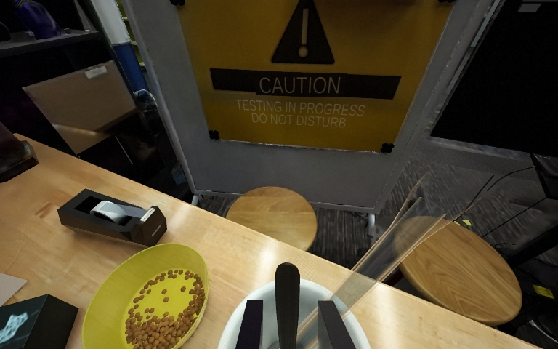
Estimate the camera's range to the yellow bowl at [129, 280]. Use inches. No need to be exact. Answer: I'd estimate 10 in.
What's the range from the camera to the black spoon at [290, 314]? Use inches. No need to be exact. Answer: That's 5 in.
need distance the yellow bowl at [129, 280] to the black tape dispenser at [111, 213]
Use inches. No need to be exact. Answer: Straight line: 4 in.
